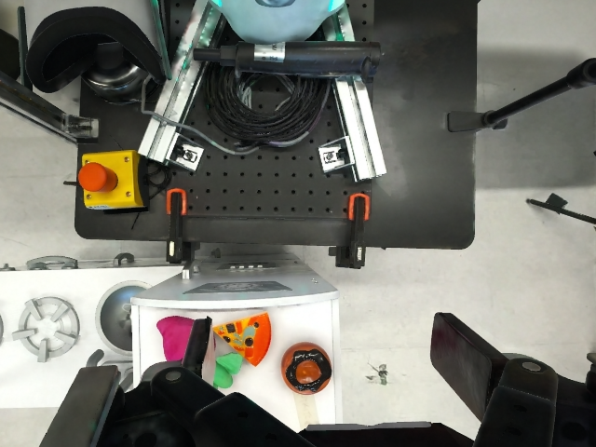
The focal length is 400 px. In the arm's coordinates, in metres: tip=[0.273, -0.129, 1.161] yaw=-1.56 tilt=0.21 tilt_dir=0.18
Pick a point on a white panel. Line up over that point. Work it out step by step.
White panel: at (302, 281)
Going straight down, the gripper lands at: (269, 242)
Offset right in the picture ≈ 0.033 m
Offset up in the picture ≈ -0.034 m
Picture right, in the arm's axes = (cos(yaw), sin(yaw)) = (cos(-1.56), sin(-1.56)) = (0.011, -1.000)
Picture up, in the arm's axes = (-sin(yaw), cos(yaw)) = (1.000, 0.011)
Move = offset right × picture right + offset up × picture up = 0.033 × (0.011, -1.000) + (-0.034) × (1.000, 0.011) = (-0.034, -0.033) m
Target = tip + move = (0.273, -0.129) + (-0.034, -0.033) = (0.239, -0.162) m
Distance to move = √((-0.034)² + (-0.033)²) = 0.047 m
Lined up before moving (within 0.02 m)? 0.047 ≥ 0.02, so no
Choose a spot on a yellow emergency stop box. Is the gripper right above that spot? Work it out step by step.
Yellow emergency stop box: at (125, 190)
Going straight down, the gripper lands at: (269, 242)
Offset right in the picture ≈ -0.208 m
Offset up in the picture ≈ 0.099 m
Picture right, in the arm's axes = (cos(yaw), sin(yaw)) = (cos(-1.56), sin(-1.56)) = (0.011, -1.000)
Picture up, in the arm's axes = (-sin(yaw), cos(yaw)) = (1.000, 0.011)
Move = offset right × picture right + offset up × picture up = -0.208 × (0.011, -1.000) + 0.099 × (1.000, 0.011) = (0.097, 0.209) m
Target = tip + move = (0.273, -0.129) + (0.097, 0.209) = (0.370, 0.080) m
Distance to move = √(0.097² + 0.209²) = 0.230 m
Lined up (within 0.02 m)? 0.230 ≥ 0.02, so no
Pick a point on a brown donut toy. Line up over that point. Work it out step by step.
Brown donut toy: at (313, 375)
Going straight down, the gripper lands at: (269, 242)
Offset right in the picture ≈ 0.033 m
Offset up in the picture ≈ -0.129 m
Picture right, in the arm's axes = (cos(yaw), sin(yaw)) = (cos(-1.56), sin(-1.56)) = (0.011, -1.000)
Picture up, in the arm's axes = (-sin(yaw), cos(yaw)) = (1.000, 0.011)
Move = offset right × picture right + offset up × picture up = 0.033 × (0.011, -1.000) + (-0.129) × (1.000, 0.011) = (-0.129, -0.034) m
Target = tip + move = (0.273, -0.129) + (-0.129, -0.034) = (0.144, -0.163) m
Distance to move = √((-0.129)² + (-0.034)²) = 0.133 m
Lined up before moving (within 0.02 m)? 0.133 ≥ 0.02, so no
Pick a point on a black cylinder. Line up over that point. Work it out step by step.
Black cylinder: at (321, 55)
Going straight down, the gripper lands at: (269, 242)
Offset right in the picture ≈ 0.059 m
Offset up in the picture ≈ 0.265 m
Picture right, in the arm's axes = (cos(yaw), sin(yaw)) = (cos(-1.56), sin(-1.56)) = (0.011, -1.000)
Picture up, in the arm's axes = (-sin(yaw), cos(yaw)) = (1.000, 0.011)
Move = offset right × picture right + offset up × picture up = 0.059 × (0.011, -1.000) + 0.265 × (1.000, 0.011) = (0.266, -0.056) m
Target = tip + move = (0.273, -0.129) + (0.266, -0.056) = (0.539, -0.185) m
Distance to move = √(0.266² + (-0.056)²) = 0.272 m
Lined up before moving (within 0.02 m)? 0.272 ≥ 0.02, so no
